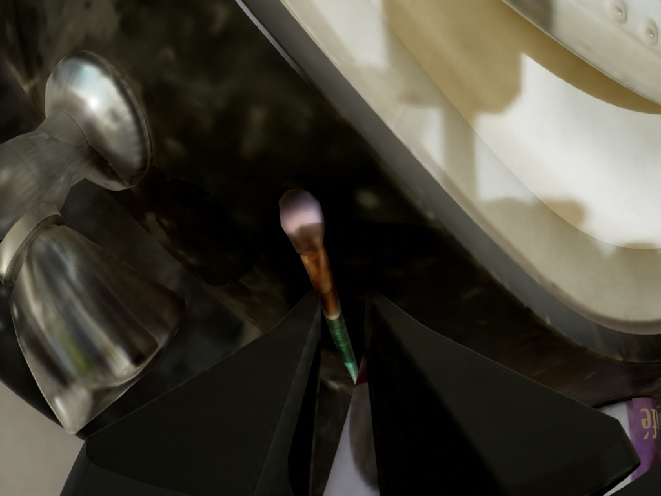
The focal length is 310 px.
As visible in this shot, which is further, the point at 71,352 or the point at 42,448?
the point at 42,448

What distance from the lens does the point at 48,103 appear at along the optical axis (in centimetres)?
6.2

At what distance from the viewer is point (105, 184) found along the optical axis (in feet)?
0.27

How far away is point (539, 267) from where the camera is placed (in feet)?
0.36

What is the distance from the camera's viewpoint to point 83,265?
47 mm

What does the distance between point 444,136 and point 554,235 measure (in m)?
0.07

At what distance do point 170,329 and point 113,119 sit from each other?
2.29 inches

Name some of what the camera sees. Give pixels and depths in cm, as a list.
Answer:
- metallic tap knob (93, 347): 4.6 cm
- makeup brush (299, 213): 7.5 cm

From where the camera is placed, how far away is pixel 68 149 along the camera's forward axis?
0.201 ft

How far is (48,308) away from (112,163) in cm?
4.8

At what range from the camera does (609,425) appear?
0.02 meters

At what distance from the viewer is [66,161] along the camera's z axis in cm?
6.2

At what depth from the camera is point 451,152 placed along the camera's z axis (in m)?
0.10

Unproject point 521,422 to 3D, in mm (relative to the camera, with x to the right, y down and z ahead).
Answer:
(20, 19, 25)

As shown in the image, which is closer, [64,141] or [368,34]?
[64,141]

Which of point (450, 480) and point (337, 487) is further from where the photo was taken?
point (337, 487)

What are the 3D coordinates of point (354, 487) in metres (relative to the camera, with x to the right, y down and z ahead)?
(0.008, 0.074, 0.078)

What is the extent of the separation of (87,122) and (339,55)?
73 mm
